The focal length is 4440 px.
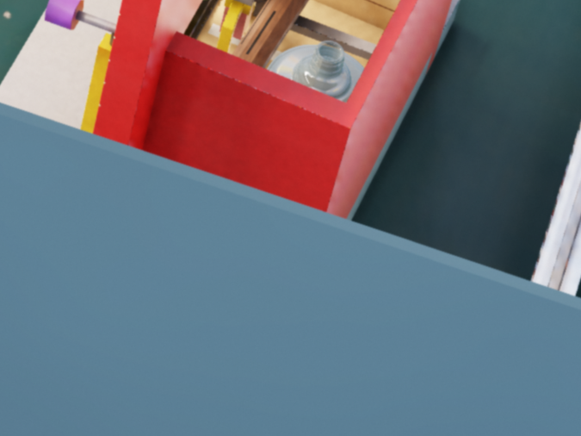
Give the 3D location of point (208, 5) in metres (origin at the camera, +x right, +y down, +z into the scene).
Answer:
(-0.056, -0.146, 3.067)

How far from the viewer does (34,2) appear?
308.2 centimetres

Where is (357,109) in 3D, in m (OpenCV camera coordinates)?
(0.042, -0.068, 2.770)

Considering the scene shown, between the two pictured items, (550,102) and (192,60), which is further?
(550,102)

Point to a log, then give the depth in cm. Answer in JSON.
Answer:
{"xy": [263, 40], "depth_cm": 296.6}

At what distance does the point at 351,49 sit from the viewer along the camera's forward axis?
3.009 metres

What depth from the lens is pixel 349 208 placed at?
296.2cm

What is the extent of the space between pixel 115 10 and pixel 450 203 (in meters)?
0.265

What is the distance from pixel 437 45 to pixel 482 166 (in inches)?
3.80

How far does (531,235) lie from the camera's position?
303.1cm

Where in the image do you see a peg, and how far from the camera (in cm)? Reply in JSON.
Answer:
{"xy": [68, 9], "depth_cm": 275.5}

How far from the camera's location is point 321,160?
279.1 centimetres

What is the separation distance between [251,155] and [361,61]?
0.873 feet

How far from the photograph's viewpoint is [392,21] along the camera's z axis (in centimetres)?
281.9

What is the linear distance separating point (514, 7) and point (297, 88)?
1.379ft

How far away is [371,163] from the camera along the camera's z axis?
2982 millimetres

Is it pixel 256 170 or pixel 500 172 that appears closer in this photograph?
pixel 256 170

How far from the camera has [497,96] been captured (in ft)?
10.178

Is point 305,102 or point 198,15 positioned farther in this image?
point 198,15
